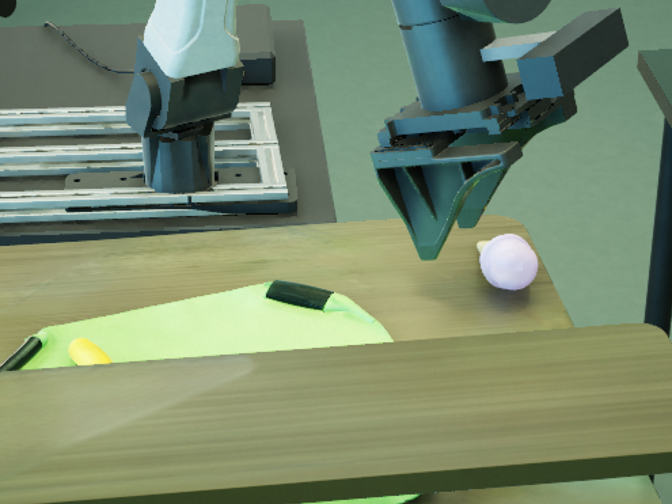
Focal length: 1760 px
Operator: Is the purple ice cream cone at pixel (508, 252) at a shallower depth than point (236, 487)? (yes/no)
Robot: no
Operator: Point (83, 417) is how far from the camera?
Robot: 0.9 meters
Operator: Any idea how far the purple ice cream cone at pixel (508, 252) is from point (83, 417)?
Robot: 0.4 meters
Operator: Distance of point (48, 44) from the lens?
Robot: 1.8 meters
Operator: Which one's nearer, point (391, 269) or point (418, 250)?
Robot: point (418, 250)
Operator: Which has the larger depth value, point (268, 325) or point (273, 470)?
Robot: point (268, 325)
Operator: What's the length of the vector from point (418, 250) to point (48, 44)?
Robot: 0.8 meters
